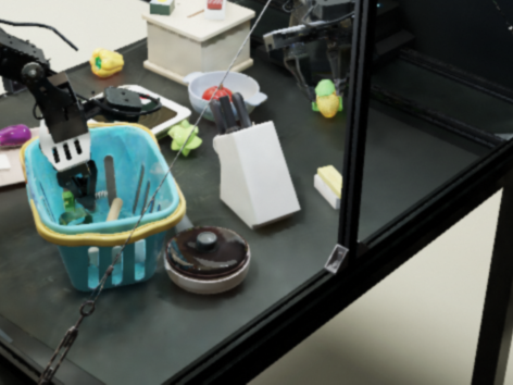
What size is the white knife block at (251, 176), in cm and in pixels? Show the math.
Actual size: about 13.9 cm
Edges: (237, 131), (267, 224)
Size in the image = sqrt((267 - 237)^2 + (224 - 131)^2) = 98 px
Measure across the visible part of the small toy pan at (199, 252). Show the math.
Actual size: about 11.2 cm
Edges: (165, 252), (248, 252)
Size in the image = 248 - 165 = 83 px
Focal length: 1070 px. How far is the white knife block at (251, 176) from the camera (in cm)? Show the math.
Distance from the camera = focal length * actual size / size in the image = 1070 * 13.9 / 98 = 151.8 cm
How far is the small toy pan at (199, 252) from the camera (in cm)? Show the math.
Distance from the camera = focal length * actual size / size in the image = 1070 * 11.2 / 83 = 144.4 cm
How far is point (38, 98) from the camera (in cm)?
133.0
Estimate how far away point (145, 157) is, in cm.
153.4
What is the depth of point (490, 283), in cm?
204.3
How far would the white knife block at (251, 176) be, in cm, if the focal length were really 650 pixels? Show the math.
Distance from the camera = focal length * actual size / size in the image = 650 * 13.9 / 98 = 92.2 cm
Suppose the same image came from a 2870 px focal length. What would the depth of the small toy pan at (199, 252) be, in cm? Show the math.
Distance from the camera = focal length * actual size / size in the image = 2870 * 11.2 / 83 = 387.3 cm
